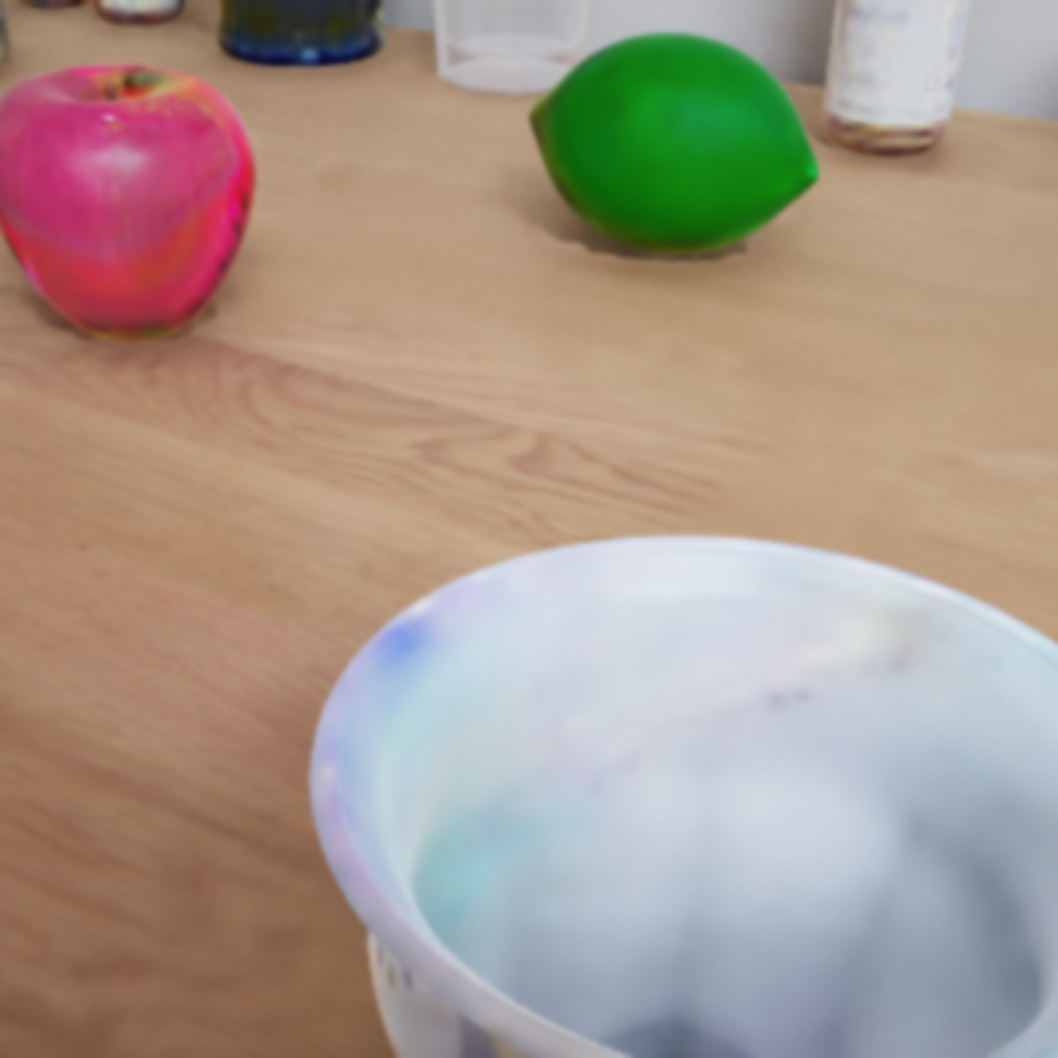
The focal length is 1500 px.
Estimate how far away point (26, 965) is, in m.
0.23
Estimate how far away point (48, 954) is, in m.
0.23
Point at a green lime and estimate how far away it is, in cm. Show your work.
Location: (635, 158)
Edges: (562, 198), (783, 88)
Apparent size = sqrt((783 - 562)**2 + (198 - 88)**2) = 247 px
Physical size ~ 7.4 cm
Depth = focal length * physical size / apparent size = 1500 * 7.4 / 247 = 44.9 cm
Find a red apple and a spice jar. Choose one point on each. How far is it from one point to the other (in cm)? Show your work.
Red apple: at (141, 205), depth ~ 38.9 cm
Spice jar: at (918, 64), depth ~ 56.0 cm
Gap in the image plane ~ 27.2 cm
Depth gap = 56.0 - 38.9 = 17.1 cm
Total distance = sqrt(gap in the image plane**2 + depth gap**2) = sqrt(27.2**2 + 17.1**2) = 32.1 cm
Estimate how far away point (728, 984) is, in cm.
20.1
